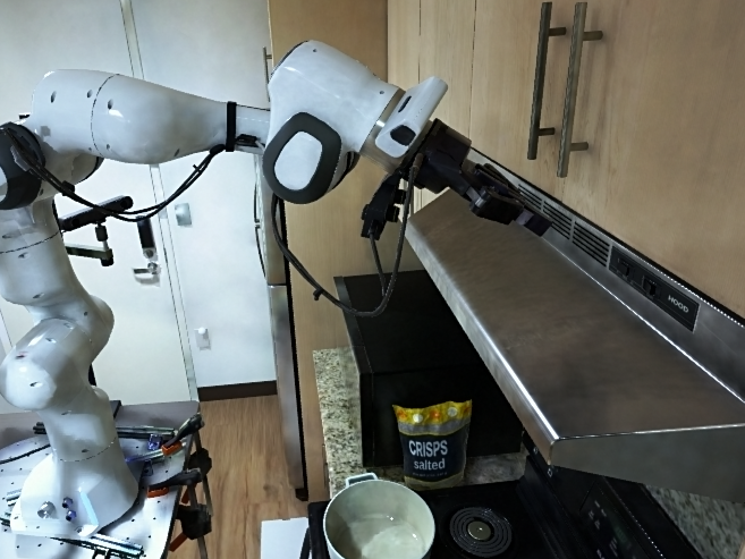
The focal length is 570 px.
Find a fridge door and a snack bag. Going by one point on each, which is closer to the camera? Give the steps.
Fridge door: at (274, 289), depth ≈ 217.2 cm
Snack bag: at (424, 463), depth ≈ 149.4 cm
Depths: 149.4 < 217.2
Answer: snack bag
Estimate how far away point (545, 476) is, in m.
1.309
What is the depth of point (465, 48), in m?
1.101
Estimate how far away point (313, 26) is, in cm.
177.2
